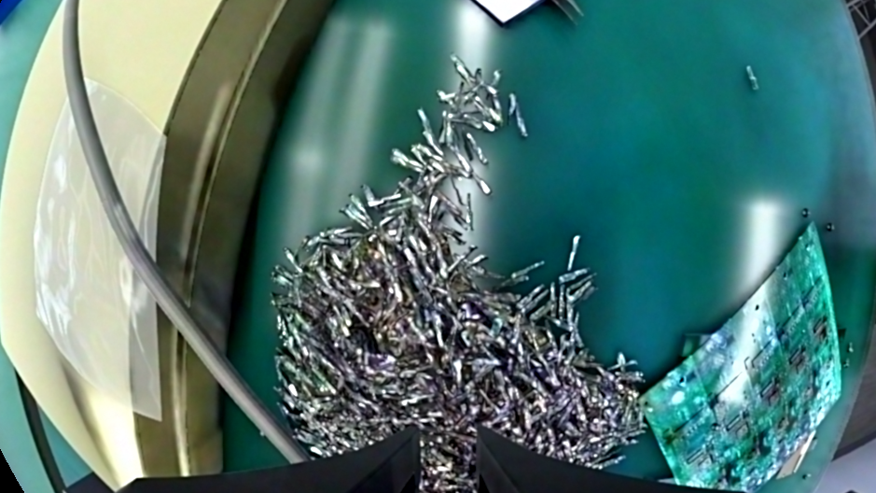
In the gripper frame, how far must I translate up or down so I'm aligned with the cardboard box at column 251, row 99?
10.9 centimeters up
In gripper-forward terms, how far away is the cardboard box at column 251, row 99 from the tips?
Approx. 2.3 centimeters
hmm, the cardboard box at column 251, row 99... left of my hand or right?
Left
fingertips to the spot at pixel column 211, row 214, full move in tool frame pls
8.8 centimeters left; 6.5 centimeters up; 2.2 centimeters forward
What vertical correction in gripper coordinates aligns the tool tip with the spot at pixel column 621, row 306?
2.9 centimeters up
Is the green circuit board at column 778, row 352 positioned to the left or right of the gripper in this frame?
Right
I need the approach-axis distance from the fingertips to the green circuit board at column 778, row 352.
Approx. 4.1 centimeters
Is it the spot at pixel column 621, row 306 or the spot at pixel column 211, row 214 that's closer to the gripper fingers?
The spot at pixel column 621, row 306
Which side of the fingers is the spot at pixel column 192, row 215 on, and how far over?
9.1 centimeters left
